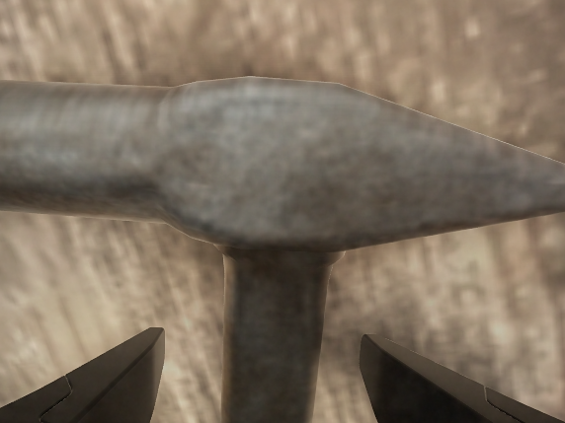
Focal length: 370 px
<question>Distance of the hammer seen at (x=320, y=189) from the lens? [centimetres]</question>
<answer>Roughly 8 cm.</answer>
<question>Distance of the point at (x=268, y=224) from the lens? [centimetres]</question>
<answer>Roughly 8 cm.</answer>
<question>Distance of the point at (x=222, y=91) from the lens? [centimetres]</question>
<answer>Roughly 7 cm.</answer>
<question>Distance of the point at (x=34, y=98) from the lens? [centimetres]</question>
<answer>Roughly 8 cm.</answer>
<question>Distance of the point at (x=111, y=193) from the lens? [centimetres]</question>
<answer>Roughly 8 cm.</answer>
<question>Distance of the point at (x=139, y=175) from the lens? [centimetres]</question>
<answer>Roughly 8 cm.</answer>
<question>please estimate depth for the point at (x=200, y=89)
[centimetres]</question>
<answer>Roughly 7 cm.</answer>
